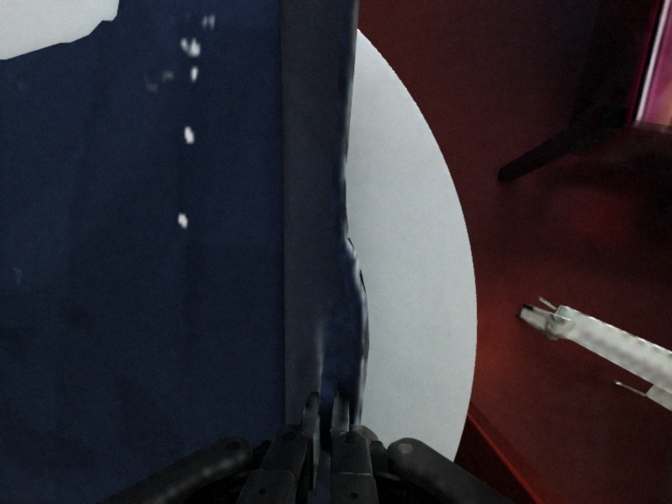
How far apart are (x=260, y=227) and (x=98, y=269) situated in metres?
0.169

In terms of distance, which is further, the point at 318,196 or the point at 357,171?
the point at 357,171

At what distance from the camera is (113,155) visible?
28.7cm

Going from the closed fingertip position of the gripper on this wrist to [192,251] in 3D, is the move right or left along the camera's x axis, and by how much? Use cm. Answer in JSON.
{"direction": "left", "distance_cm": 13.0}

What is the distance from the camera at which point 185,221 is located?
28.2cm

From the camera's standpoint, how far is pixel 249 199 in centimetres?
26.2

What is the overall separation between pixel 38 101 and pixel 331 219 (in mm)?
337

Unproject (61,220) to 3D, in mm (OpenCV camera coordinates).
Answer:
(-265, -31, 290)

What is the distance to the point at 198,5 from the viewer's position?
0.902 feet

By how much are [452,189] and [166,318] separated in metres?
0.295

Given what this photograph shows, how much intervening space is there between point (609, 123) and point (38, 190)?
878mm

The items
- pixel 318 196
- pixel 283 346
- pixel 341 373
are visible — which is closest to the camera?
pixel 341 373

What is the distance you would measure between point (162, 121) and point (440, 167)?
10.45 inches

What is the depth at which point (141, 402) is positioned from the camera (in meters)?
0.285

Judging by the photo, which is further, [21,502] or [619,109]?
[619,109]

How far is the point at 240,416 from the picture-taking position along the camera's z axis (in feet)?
0.864

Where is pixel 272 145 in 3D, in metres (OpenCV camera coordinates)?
(-0.054, -0.091, 0.257)

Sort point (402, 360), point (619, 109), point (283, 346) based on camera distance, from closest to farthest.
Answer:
point (283, 346)
point (402, 360)
point (619, 109)

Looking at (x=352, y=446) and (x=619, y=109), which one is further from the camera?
(x=619, y=109)

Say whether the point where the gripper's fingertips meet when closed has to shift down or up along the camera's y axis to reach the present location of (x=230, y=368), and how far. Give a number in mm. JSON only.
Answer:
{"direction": "down", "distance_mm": 24}

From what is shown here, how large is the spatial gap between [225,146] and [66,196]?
0.168m

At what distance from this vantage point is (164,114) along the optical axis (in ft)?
0.929

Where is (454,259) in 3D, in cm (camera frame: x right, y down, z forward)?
(11.0, 0.7, 27.8)

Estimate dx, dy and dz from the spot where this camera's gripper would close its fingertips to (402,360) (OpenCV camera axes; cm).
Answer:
(6.6, 2.1, 12.9)

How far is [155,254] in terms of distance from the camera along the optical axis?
28.5 centimetres

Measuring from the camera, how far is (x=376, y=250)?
0.924ft

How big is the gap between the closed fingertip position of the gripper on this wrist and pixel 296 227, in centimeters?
12.7
